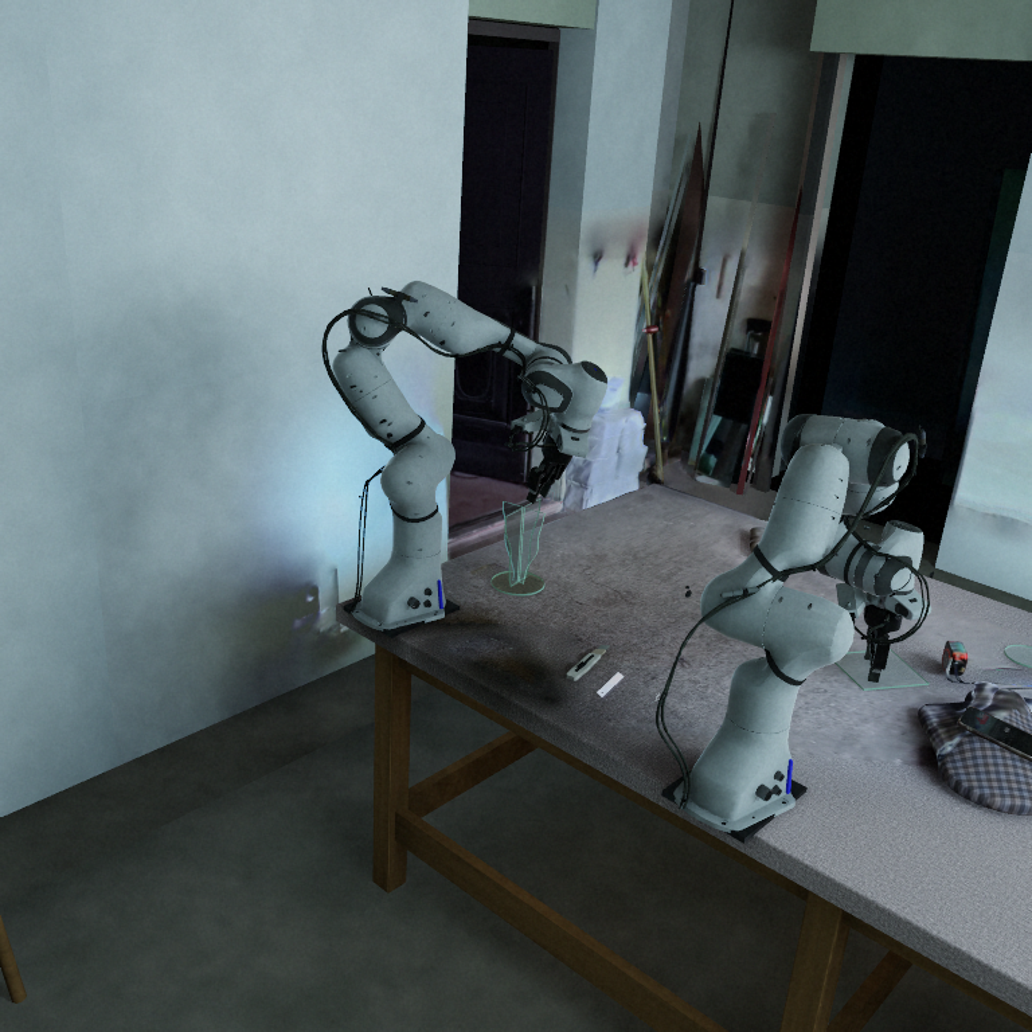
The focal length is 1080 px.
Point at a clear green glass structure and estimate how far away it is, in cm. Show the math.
Location: (515, 579)
Endpoints: (517, 595), (518, 505)
Size in the image = √((518 − 517)² + (595 − 505)²) = 90 px
Physical size ≈ 21.5 cm
Depth = focal length × physical size / size in the image = 1080 × 21.5 / 90 = 258.0 cm
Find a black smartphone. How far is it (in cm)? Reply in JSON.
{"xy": [1003, 731], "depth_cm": 201.2}
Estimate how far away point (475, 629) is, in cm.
239.5
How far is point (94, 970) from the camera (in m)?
2.46
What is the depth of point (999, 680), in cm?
232.4
